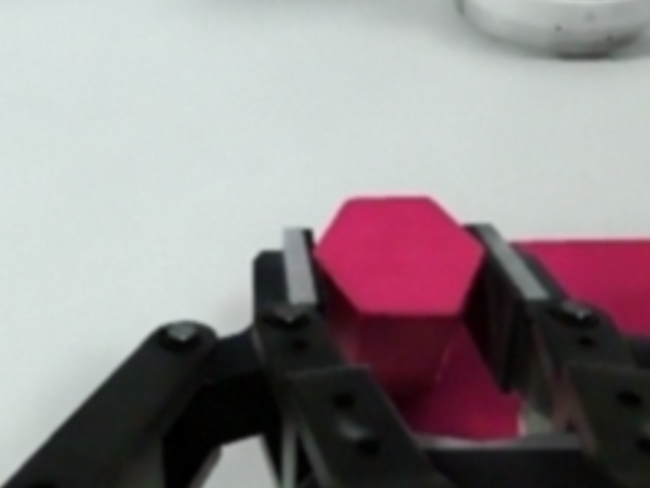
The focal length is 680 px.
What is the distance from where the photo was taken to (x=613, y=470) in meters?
0.086

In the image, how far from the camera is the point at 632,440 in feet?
0.300

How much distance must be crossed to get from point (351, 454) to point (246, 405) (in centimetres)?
3.7

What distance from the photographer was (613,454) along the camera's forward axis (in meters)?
0.089

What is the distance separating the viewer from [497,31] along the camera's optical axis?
30.7 cm

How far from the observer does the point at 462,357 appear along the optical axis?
6.88 inches

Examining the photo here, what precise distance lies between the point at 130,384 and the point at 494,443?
0.174 feet

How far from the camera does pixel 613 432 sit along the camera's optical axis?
0.304 ft

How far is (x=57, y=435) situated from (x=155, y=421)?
13mm

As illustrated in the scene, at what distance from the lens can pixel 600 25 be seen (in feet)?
0.963

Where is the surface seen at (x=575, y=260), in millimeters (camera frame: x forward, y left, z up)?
(197, -65, -4)

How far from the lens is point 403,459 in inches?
3.37

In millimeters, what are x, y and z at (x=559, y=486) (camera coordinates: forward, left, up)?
(91, -28, -30)

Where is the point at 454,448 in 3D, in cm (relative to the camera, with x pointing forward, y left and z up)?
(9.6, -1.6, -2.7)

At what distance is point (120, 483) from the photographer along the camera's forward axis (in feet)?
0.289
